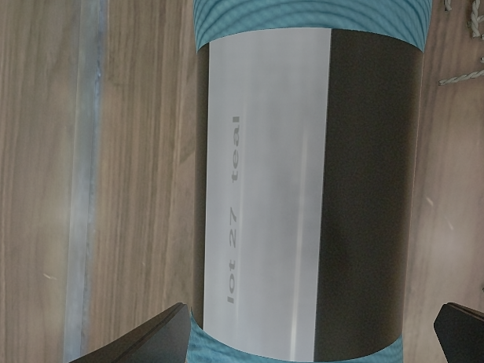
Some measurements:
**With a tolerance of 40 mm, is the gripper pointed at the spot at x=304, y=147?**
Yes.

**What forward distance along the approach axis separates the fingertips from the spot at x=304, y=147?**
About 48 mm.

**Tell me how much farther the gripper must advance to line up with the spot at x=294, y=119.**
About 53 mm.

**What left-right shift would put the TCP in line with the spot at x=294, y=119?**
Left 4 mm.

